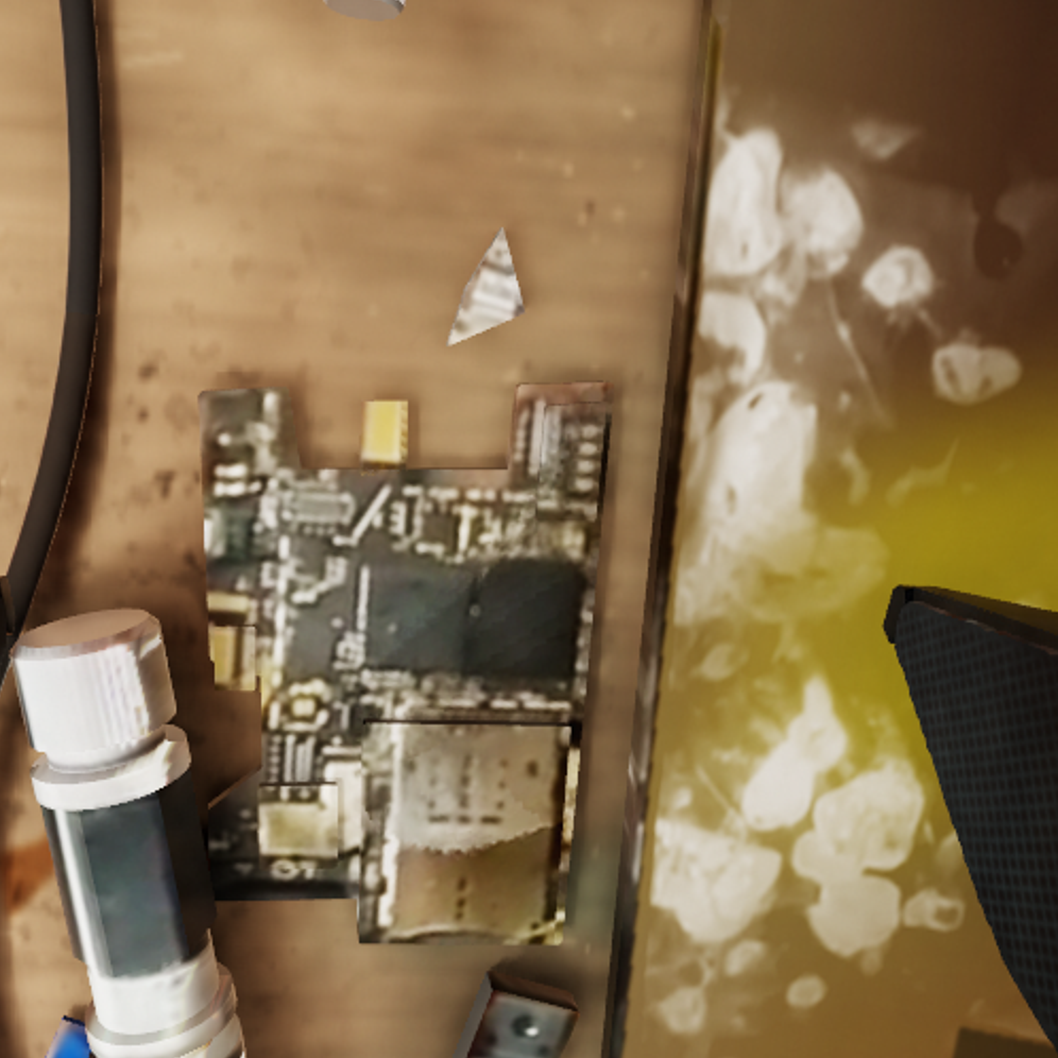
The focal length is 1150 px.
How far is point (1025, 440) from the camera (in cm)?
13.6
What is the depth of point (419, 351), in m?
0.13
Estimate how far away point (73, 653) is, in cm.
11.7
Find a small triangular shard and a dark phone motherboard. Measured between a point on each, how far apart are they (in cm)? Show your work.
Small triangular shard: pixel (491, 281), depth ≈ 12.8 cm
Dark phone motherboard: pixel (425, 693), depth ≈ 13.6 cm
Gap across the image ≈ 4.8 cm
Depth gap = 13.6 - 12.8 = 0.8 cm
Total distance = sqrt(gap across the image^2 + depth gap^2) = sqrt(4.8^2 + 0.8^2) = 4.9 cm
